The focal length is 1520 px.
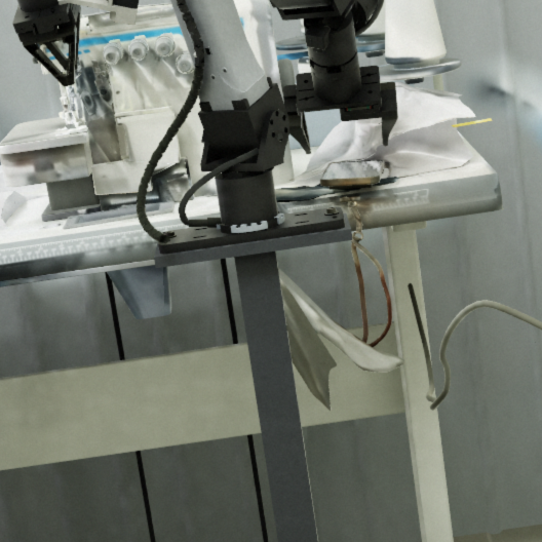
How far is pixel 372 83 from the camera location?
180.9 cm

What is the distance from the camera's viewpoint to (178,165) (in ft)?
6.370

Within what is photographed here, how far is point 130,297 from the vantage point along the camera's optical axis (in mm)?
1976

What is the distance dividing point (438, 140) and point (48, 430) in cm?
73.3

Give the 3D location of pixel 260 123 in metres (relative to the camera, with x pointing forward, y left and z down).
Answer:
(1.591, 0.011, -0.154)

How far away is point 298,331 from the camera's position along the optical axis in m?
1.834

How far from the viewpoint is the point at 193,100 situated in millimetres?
1598

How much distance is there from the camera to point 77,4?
174.6 centimetres

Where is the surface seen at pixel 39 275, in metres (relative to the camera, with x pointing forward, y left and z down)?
(1.836, 0.279, 0.006)

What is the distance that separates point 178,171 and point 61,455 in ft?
1.766

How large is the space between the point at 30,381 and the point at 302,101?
677 millimetres

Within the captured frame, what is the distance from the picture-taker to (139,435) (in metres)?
2.245

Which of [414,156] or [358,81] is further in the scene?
[414,156]

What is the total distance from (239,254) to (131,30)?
18.30 inches

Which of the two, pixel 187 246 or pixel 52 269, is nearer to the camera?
pixel 187 246

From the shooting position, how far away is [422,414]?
215.0cm

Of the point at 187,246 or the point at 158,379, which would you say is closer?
the point at 187,246

